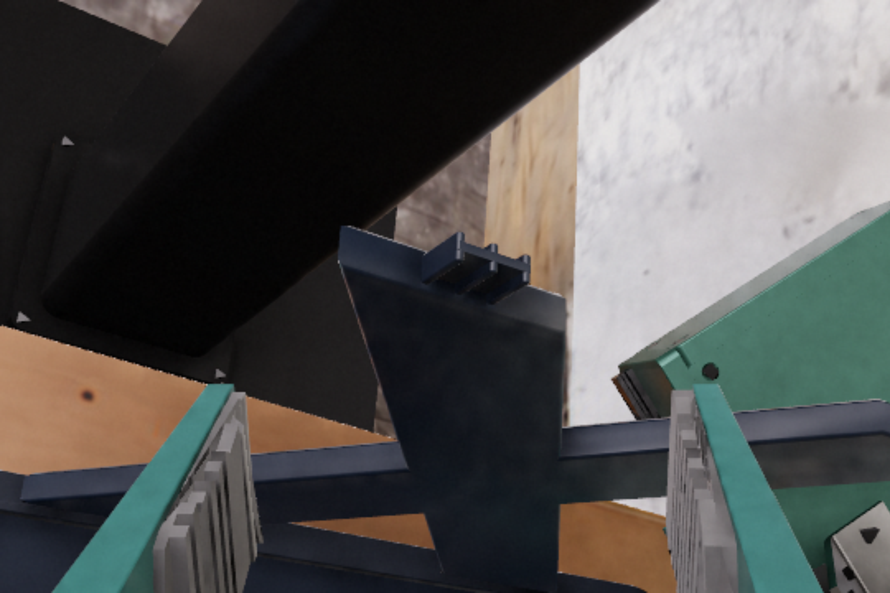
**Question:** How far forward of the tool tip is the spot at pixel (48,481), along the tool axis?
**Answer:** ~8.1 centimetres

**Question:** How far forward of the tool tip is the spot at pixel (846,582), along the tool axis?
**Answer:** ~8.3 centimetres

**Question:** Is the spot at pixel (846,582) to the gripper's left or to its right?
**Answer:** right

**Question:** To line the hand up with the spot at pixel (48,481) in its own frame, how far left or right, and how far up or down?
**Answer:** left 10.0 centimetres / down 4.7 centimetres

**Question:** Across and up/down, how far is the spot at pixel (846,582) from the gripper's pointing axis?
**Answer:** right 8.6 centimetres / down 7.5 centimetres

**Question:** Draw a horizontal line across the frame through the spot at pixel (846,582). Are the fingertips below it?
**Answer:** no

